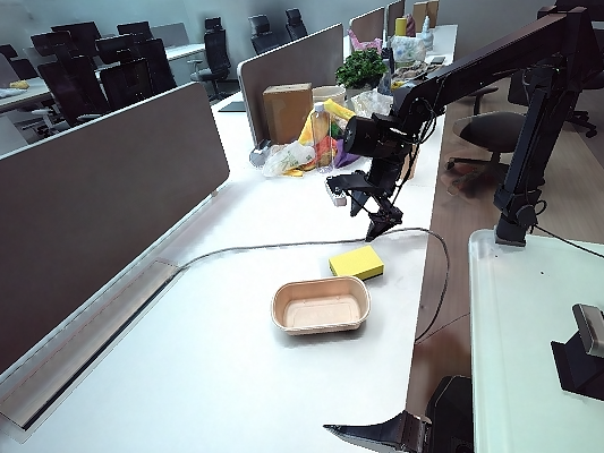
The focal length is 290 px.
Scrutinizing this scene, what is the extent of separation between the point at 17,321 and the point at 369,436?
665mm

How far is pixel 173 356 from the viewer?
56.1 centimetres

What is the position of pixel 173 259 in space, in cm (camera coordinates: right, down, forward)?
(-33.4, 8.8, 78.0)

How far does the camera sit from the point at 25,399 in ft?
1.761

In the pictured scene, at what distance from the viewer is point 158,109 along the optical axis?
0.756 meters

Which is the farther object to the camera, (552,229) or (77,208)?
(552,229)

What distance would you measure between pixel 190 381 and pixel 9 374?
0.368m

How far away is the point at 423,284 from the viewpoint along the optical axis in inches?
59.02

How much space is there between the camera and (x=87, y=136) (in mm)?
622

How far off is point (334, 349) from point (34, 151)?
0.650m

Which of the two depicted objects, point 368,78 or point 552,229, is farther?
point 552,229

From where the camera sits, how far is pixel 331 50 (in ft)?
5.671

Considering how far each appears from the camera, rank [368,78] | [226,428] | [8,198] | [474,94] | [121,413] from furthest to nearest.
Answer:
1. [474,94]
2. [368,78]
3. [8,198]
4. [121,413]
5. [226,428]

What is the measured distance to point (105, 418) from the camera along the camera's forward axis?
492mm

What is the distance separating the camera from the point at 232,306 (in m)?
0.633

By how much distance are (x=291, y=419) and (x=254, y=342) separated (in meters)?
0.154

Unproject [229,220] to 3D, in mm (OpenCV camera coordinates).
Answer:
(-217, -19, 888)
